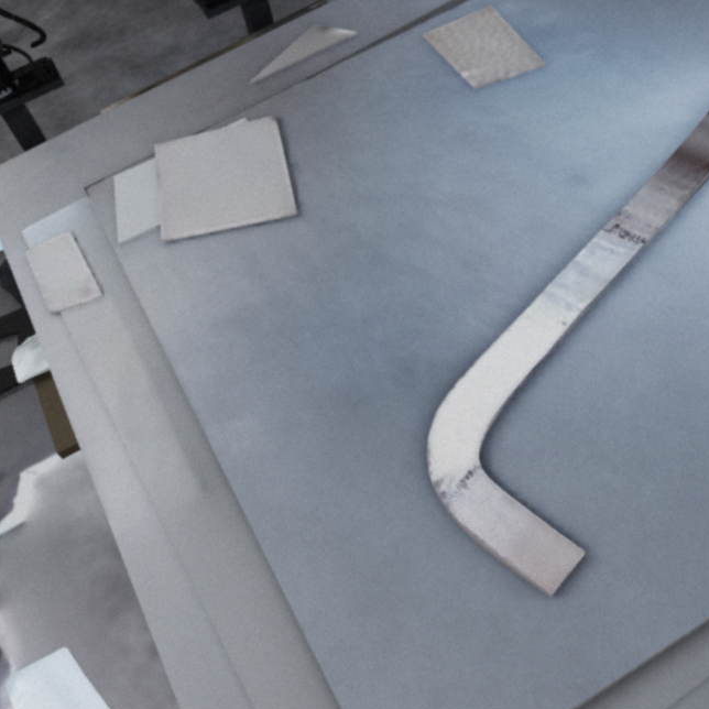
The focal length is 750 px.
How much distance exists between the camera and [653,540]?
72.0 centimetres

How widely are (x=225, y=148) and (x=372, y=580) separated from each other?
68.9 cm

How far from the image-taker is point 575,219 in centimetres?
95.2

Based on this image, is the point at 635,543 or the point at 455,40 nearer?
the point at 635,543

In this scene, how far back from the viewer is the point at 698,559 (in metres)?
0.70

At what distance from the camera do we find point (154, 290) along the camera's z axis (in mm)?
992

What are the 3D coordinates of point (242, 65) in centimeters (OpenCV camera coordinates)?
(-19.1, -49.4, 127.5)

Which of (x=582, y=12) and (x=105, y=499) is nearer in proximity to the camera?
(x=105, y=499)

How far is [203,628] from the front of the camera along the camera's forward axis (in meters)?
0.75

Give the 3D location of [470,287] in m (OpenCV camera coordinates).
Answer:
(0.141, -0.081, 0.917)

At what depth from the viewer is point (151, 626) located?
0.76 metres

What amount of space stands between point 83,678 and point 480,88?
4.893ft

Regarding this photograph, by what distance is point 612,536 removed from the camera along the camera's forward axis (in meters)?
0.73

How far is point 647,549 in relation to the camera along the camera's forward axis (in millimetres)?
715

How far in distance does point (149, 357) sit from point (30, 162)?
19.48 inches

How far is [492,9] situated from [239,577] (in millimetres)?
966

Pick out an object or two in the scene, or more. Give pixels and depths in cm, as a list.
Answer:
- small offcut (64,274): 105.1 cm
- light square scrap (233,172): 108.6 cm

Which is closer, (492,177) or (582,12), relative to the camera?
(492,177)
